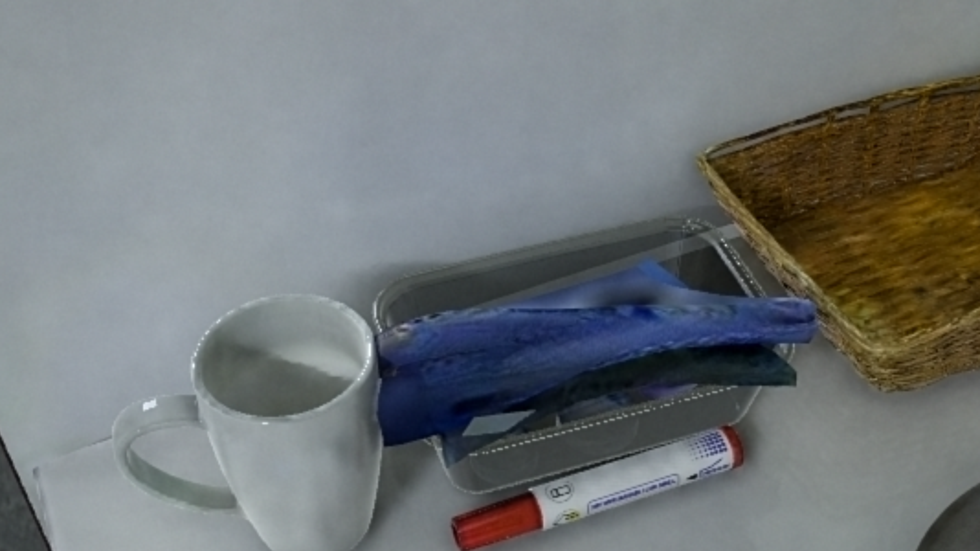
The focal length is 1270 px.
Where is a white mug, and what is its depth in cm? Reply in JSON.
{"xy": [323, 430], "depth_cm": 46.9}
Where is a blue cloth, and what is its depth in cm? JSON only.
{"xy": [639, 302], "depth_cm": 57.8}
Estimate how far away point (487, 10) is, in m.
0.535
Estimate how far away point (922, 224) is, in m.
0.703
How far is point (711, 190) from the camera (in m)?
0.673
